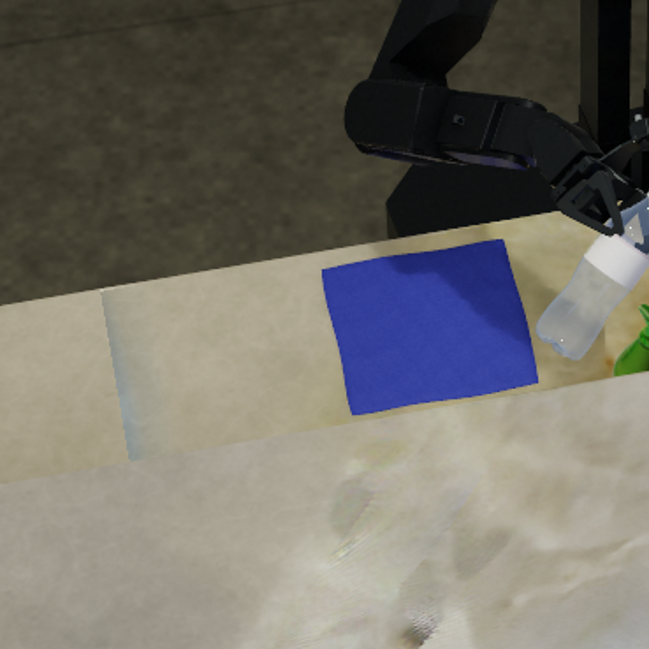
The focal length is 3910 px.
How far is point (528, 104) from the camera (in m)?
4.609
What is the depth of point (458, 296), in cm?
485.1
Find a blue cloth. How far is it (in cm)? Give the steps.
Position in the image: (414, 336)
Edges: (338, 345), (523, 307)
Size in pixels = sqrt((523 - 338)^2 + (345 - 307)^2) = 189 px
Actual size ≈ 23.5 cm
Depth = focal length * actual size / size in pixels = 3910 * 23.5 / 189 = 486.2 cm
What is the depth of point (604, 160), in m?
4.529
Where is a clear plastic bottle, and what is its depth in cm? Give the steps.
Position in the image: (591, 291)
Edges: (580, 259), (629, 293)
Size in pixels = sqrt((629 - 580)^2 + (293 - 259)^2) = 60 px
Actual size ≈ 6.9 cm
Depth = focal length * actual size / size in pixels = 3910 * 6.9 / 60 = 449.6 cm
